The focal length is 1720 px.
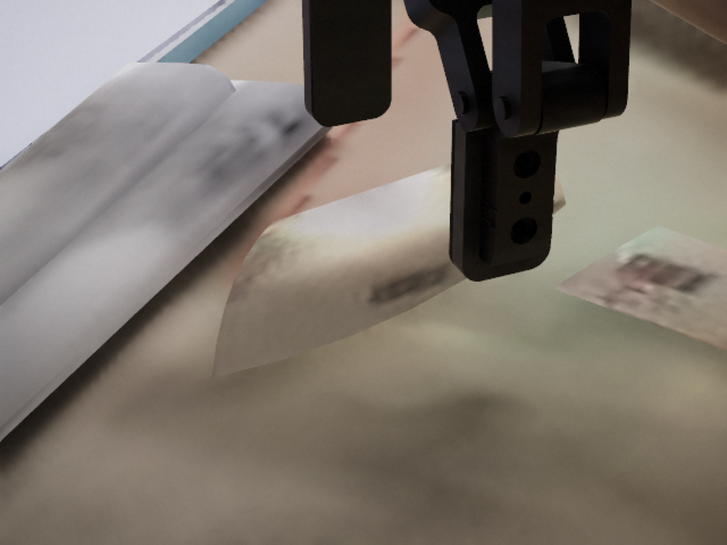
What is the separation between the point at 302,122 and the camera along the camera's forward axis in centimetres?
48.7

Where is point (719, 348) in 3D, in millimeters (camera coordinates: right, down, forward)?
(83, 18, 398)

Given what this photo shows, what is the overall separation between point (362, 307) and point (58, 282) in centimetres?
7.3

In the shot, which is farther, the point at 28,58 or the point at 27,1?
the point at 27,1

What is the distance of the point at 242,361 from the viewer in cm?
38.7

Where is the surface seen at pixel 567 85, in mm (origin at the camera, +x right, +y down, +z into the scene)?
(40, -37, 335)

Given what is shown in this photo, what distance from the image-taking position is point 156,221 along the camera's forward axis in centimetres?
43.2

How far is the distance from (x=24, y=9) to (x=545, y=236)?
0.847ft

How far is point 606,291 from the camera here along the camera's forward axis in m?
0.422

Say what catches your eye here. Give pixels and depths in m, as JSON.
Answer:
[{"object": "smaller paper label", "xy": [670, 266], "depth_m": 0.431}]

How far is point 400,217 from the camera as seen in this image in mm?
435

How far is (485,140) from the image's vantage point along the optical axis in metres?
0.360

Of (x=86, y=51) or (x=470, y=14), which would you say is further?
(x=86, y=51)

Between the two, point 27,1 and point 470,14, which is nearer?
point 470,14

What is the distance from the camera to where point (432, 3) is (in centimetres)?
34.8

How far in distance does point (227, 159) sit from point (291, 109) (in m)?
0.036

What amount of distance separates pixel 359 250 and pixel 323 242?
11mm

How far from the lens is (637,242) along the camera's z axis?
0.443 m
